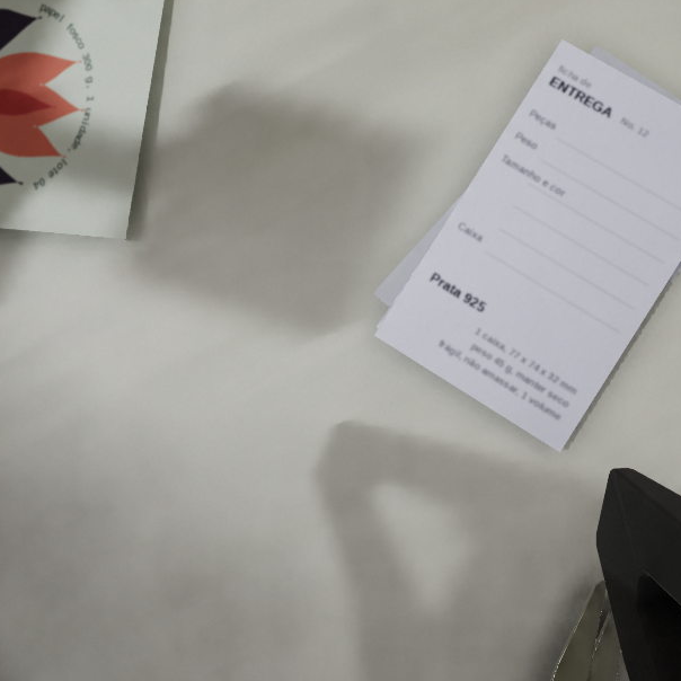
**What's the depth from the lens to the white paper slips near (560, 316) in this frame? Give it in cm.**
I'd estimate 18.3cm.

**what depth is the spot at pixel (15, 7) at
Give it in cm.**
19.7cm.

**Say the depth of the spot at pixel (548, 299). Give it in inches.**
Around 7.2in.

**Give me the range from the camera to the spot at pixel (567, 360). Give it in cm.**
Its depth is about 18.2cm.

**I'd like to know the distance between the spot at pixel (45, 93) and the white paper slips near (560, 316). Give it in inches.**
Roughly 5.2in.

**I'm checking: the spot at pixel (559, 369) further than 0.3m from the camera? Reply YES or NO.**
NO

